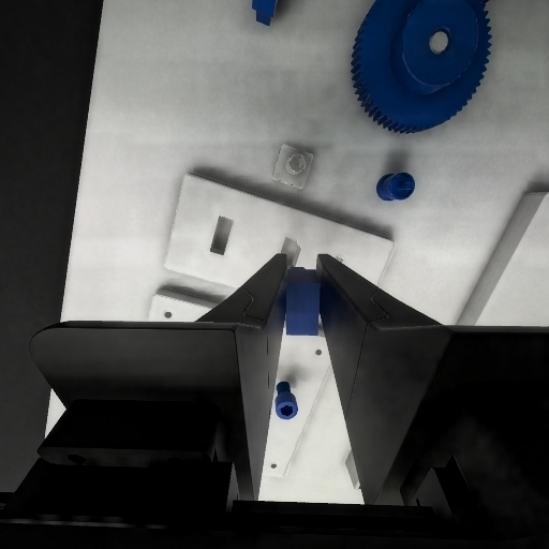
What's the distance from my viewpoint to the spot at (x=148, y=268)?
A: 24.8cm B: 9.3cm C: 15.2cm D: 5.7cm
C
Next, the distance between the small blue fastener at (x=281, y=402) and the blue block at (x=305, y=322).
A: 7.3cm B: 11.2cm C: 17.2cm
A
distance from camera to the blue block at (x=305, y=322)?
A: 10.1cm B: 4.8cm C: 45.5cm D: 21.5cm
A
ok so the spot at (x=527, y=79) and the spot at (x=403, y=3), which one is further away from the camera in this shot
A: the spot at (x=403, y=3) B: the spot at (x=527, y=79)
B
Need the closer of the spot at (x=268, y=469) and the small blue fastener at (x=281, y=402) to the camera.
A: the spot at (x=268, y=469) B: the small blue fastener at (x=281, y=402)
B
what's the real distance the spot at (x=474, y=177) to the spot at (x=219, y=177)
A: 14.0cm B: 7.1cm
A
Based on this photo, what's the distance between the spot at (x=20, y=211) and the spot at (x=403, y=3)?
A: 21.1cm B: 29.8cm
A
Could you estimate how far the spot at (x=20, y=211) is from the camera?
A: 1.4cm B: 6.7cm C: 14.5cm D: 3.1cm
C
